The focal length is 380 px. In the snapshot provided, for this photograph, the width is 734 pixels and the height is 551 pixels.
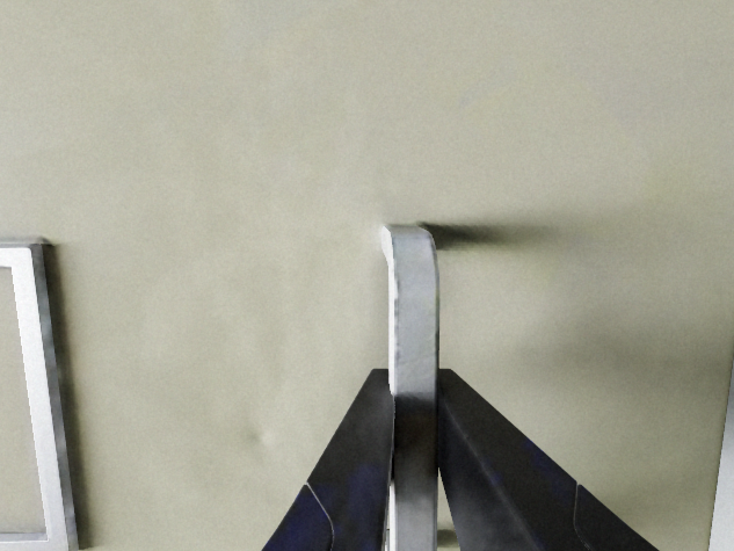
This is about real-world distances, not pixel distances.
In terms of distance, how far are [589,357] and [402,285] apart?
0.224 feet

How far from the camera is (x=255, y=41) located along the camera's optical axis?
3.56 inches

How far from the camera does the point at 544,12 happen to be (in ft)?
0.300

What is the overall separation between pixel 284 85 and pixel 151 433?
98 millimetres

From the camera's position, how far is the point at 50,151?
0.305ft

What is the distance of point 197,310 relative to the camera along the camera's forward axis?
0.100m

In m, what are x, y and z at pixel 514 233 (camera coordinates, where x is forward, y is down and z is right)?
(0.100, -0.011, 0.038)

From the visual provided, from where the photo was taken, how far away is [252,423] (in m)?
0.106

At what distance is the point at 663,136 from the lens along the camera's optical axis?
97mm

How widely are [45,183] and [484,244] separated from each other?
11.1 cm

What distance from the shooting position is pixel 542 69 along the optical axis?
9.4 cm

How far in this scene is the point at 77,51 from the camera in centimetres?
9.0

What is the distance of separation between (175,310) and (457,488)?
7.9cm

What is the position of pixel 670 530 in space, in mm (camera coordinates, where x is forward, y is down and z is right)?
(116, 75, 90)

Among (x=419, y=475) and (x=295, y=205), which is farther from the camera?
(x=295, y=205)

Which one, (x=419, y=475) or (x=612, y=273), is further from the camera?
(x=612, y=273)

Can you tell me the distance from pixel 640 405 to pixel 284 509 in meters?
0.104

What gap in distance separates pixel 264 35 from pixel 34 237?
0.077 m

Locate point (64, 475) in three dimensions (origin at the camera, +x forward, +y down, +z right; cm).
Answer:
(10.5, 5.4, -8.2)

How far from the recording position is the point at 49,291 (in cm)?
9.8

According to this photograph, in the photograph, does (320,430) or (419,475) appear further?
(320,430)
